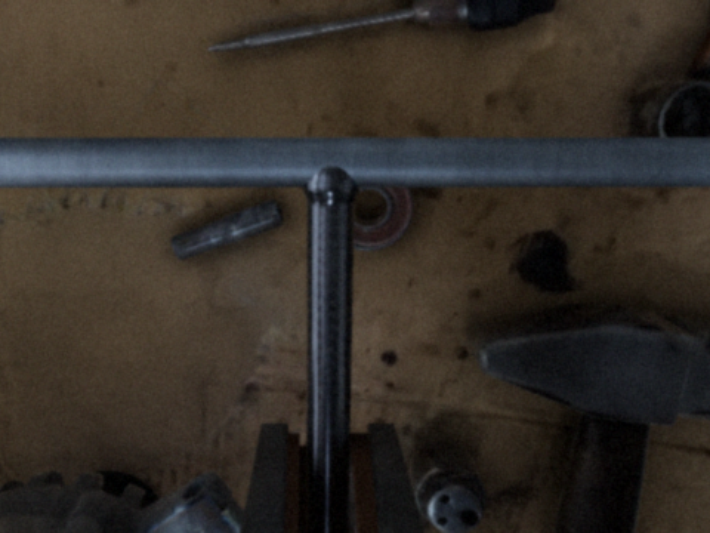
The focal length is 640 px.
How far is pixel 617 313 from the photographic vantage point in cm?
30.0

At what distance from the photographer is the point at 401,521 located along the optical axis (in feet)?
0.302

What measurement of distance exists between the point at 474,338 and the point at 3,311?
230 millimetres

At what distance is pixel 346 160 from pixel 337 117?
0.670 feet

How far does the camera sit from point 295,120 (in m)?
0.288

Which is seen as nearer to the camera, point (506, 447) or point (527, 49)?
point (527, 49)

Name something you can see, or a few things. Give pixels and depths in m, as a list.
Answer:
- hammer [703,378]: 0.286 m
- small metal cylinder [244,218]: 0.288 m
- screwdriver [484,12]: 0.261 m

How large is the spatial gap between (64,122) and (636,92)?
0.826ft

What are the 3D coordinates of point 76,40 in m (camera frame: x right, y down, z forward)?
(-0.122, -0.099, 0.275)

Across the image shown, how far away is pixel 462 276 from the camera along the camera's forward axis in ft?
1.023

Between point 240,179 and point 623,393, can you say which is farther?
point 623,393

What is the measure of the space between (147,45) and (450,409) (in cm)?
22.7

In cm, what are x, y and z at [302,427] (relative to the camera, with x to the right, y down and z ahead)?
(-2.7, 8.3, 33.4)

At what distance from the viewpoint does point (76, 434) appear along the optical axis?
33.2cm

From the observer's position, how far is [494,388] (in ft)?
1.082

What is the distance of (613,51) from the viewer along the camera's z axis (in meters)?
0.283

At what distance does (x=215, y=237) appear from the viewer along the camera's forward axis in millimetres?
290
